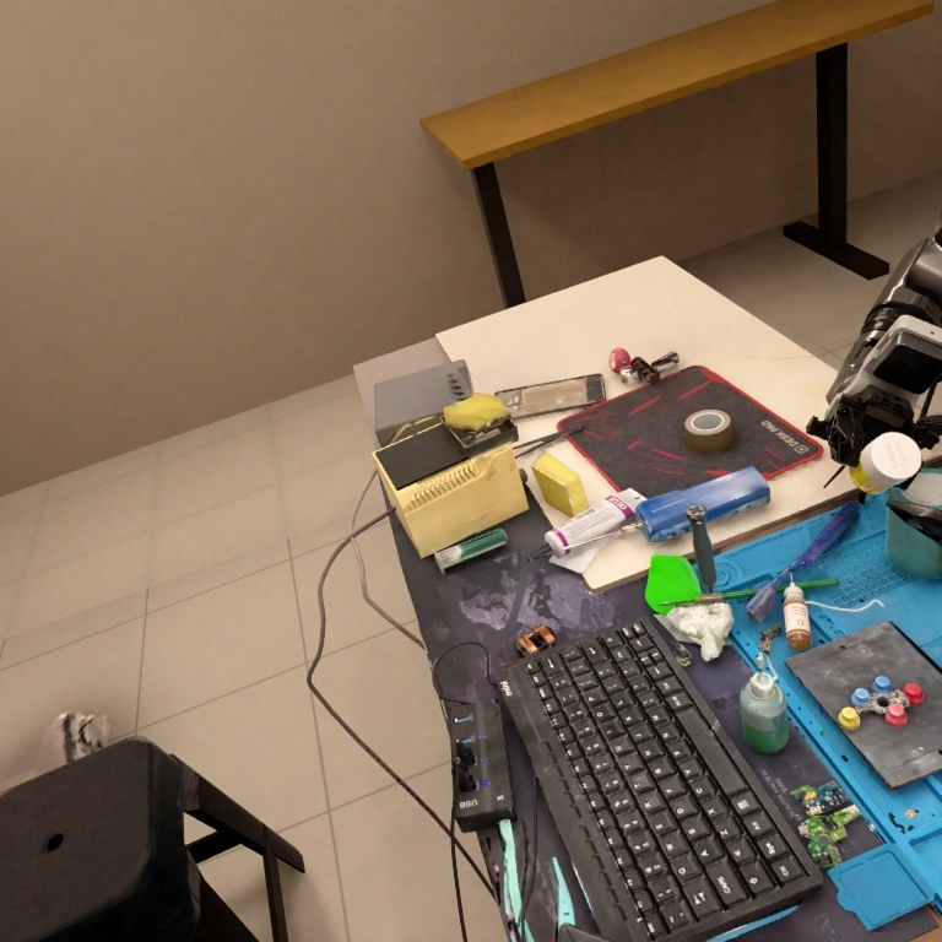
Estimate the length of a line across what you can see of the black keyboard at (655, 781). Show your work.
True span ≈ 14.8 cm
Edges: (554, 823), (737, 748)
Span in pixels = √((737 − 554)² + (823 − 748)²) = 198 px
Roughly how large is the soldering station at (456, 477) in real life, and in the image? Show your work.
True span ≈ 14.2 cm
Edges: (395, 506), (513, 451)
Span in pixels = √((513 − 395)² + (506 − 451)²) = 130 px
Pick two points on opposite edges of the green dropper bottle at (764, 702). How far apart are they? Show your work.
True span ≈ 3.2 cm
Edges: (741, 705), (786, 700)
Span in pixels = √((786 − 741)² + (705 − 700)²) = 45 px
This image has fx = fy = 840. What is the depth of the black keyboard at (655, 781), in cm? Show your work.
Depth = focal length × true span / span in pixels = 840 × 14.8 / 198 = 62.8 cm
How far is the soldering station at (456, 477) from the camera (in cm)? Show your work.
Depth = focal length × true span / span in pixels = 840 × 14.2 / 130 = 91.8 cm
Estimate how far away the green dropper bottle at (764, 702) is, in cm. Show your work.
Depth = focal length × true span / span in pixels = 840 × 3.2 / 45 = 59.7 cm
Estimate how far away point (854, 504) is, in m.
0.806
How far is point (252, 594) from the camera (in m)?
2.148
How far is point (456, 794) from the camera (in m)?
0.615
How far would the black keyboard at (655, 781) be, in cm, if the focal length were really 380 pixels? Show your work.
Depth = focal length × true span / span in pixels = 380 × 14.8 / 198 = 28.4 cm
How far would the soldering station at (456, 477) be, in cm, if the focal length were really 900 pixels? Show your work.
Depth = focal length × true span / span in pixels = 900 × 14.2 / 130 = 98.3 cm
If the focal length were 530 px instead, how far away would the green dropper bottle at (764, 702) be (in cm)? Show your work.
Depth = focal length × true span / span in pixels = 530 × 3.2 / 45 = 37.7 cm
